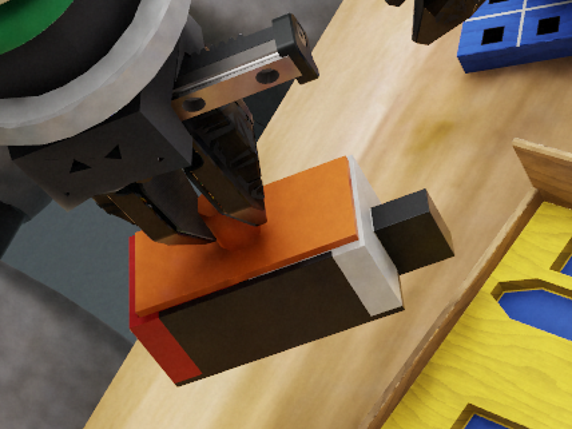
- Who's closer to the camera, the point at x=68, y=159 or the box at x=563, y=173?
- the point at x=68, y=159
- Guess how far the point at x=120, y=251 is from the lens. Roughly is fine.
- 68 in
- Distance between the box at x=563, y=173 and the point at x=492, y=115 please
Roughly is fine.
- 4 in
